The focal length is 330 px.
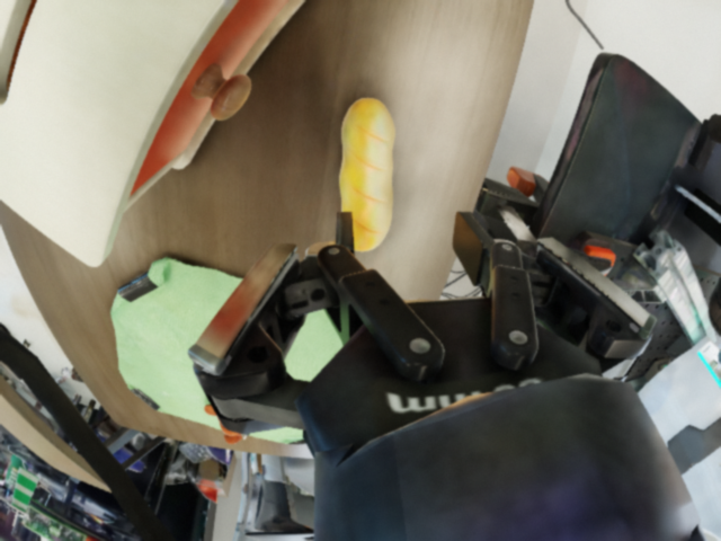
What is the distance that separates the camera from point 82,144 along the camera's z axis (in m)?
0.077

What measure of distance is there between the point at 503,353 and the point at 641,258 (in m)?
0.267

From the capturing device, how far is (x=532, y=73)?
0.757 m

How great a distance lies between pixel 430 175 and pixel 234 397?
0.591 feet

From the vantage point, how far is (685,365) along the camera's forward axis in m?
0.274

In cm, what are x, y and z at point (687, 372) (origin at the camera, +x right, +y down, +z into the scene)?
(42.1, 13.1, 26.8)

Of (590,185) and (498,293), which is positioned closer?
(498,293)

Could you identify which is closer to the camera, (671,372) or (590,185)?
(590,185)

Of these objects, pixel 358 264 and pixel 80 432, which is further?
pixel 358 264

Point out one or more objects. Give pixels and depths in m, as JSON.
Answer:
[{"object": "yellow toy bread", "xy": [370, 142], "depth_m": 0.170}]

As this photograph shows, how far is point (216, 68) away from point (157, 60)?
53 millimetres

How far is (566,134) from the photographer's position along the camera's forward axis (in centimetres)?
87.1

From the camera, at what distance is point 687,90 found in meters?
0.713

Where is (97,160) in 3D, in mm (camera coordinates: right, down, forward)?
(-86, -36, 82)

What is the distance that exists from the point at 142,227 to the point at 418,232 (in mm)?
210

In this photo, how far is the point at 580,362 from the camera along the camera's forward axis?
7.5cm

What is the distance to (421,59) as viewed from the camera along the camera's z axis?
0.534ft

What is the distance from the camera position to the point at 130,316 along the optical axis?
0.897 ft
